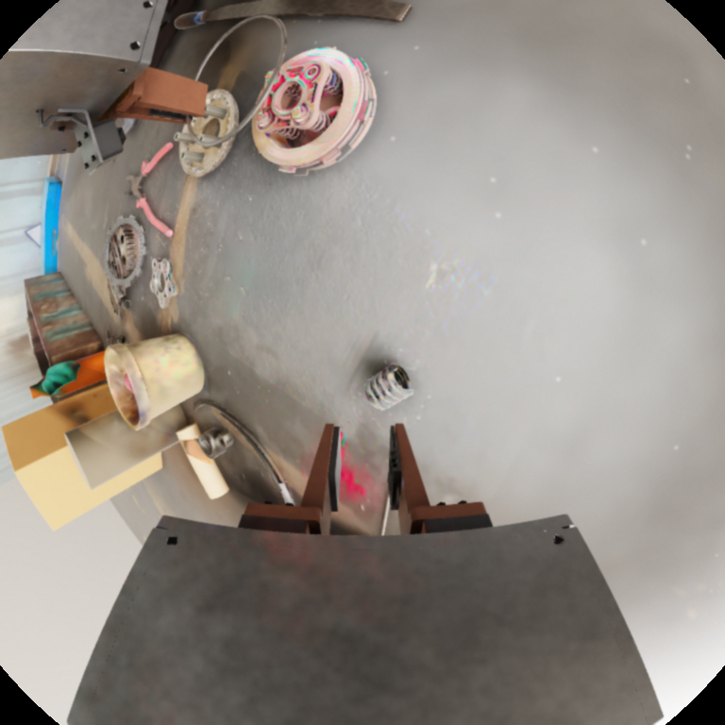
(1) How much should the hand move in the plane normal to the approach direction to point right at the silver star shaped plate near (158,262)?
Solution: 28.2 cm left and 8.2 cm up.
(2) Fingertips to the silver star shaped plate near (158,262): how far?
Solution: Approximately 39.3 cm.
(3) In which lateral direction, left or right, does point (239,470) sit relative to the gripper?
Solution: Left.
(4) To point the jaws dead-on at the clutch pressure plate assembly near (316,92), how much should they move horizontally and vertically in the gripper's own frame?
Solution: 3.2 cm left and 20.6 cm up.
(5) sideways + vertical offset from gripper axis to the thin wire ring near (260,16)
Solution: 6.3 cm left and 25.5 cm up.
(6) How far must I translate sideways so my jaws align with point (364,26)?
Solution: 0.1 cm right.
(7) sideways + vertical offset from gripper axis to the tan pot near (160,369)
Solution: 23.5 cm left and 3.3 cm down.
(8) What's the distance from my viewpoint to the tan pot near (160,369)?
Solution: Approximately 32.9 cm.
